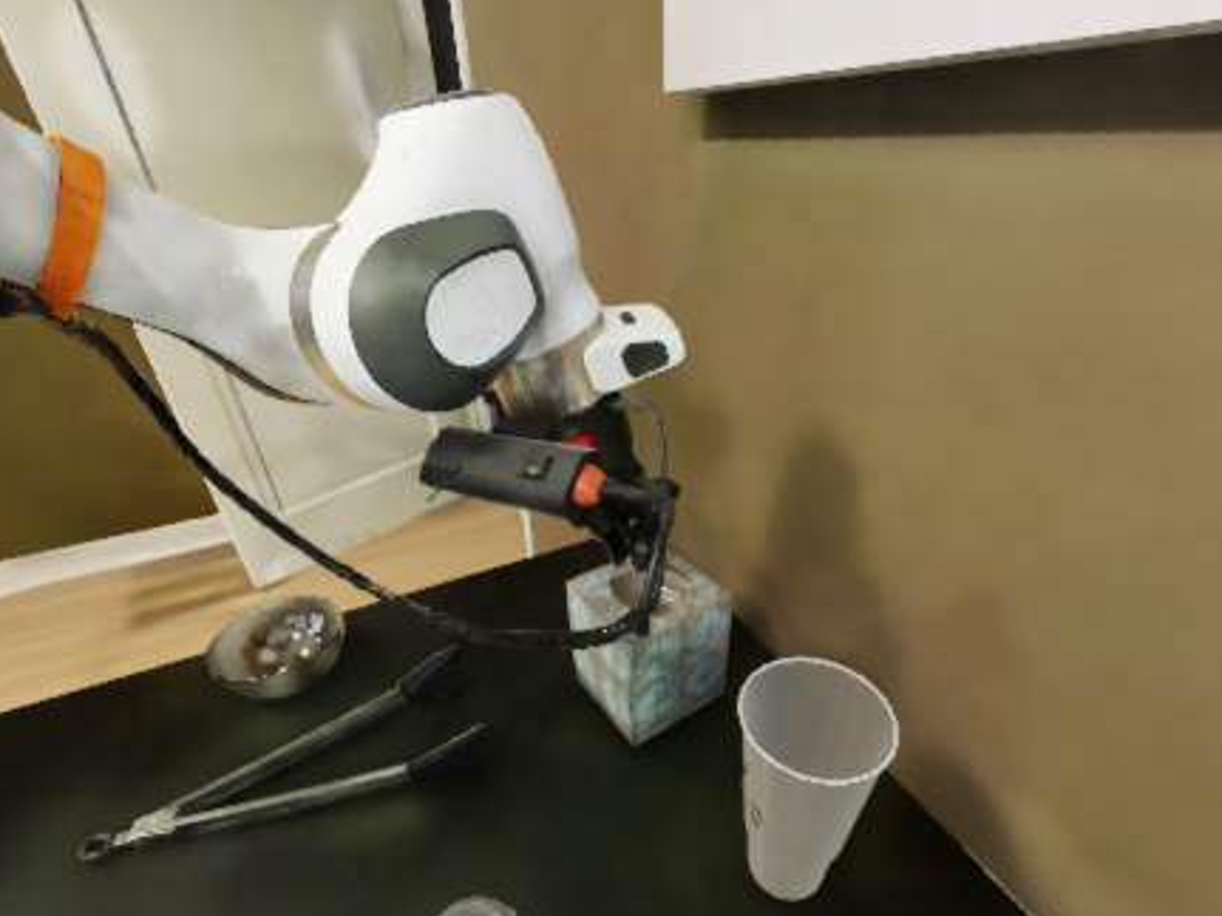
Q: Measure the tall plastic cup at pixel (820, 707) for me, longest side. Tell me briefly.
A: Around 144 mm long.
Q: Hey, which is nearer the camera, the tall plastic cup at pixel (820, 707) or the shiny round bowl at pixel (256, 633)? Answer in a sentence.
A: Pretty sure it's the tall plastic cup.
